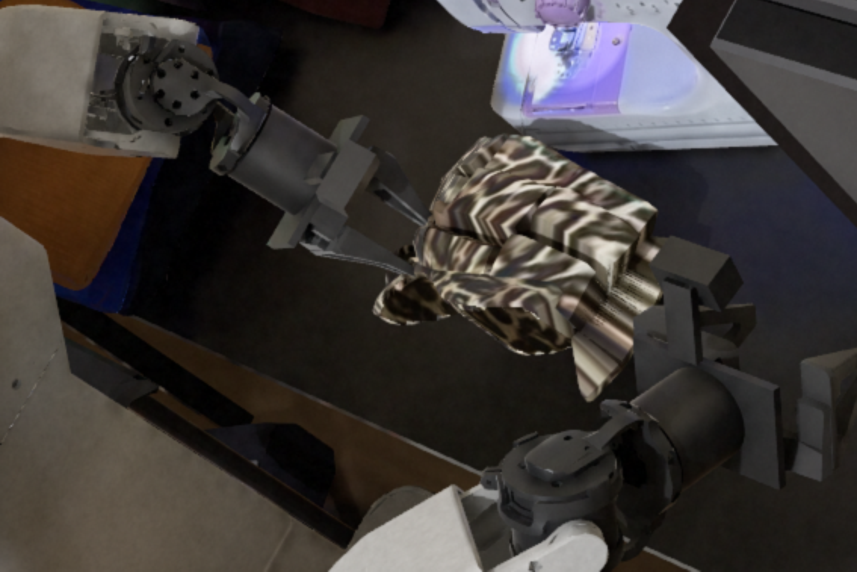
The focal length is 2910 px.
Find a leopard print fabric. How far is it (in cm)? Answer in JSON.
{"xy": [488, 262], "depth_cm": 195.4}
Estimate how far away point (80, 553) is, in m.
1.995
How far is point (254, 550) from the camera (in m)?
2.119
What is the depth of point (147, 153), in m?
1.971
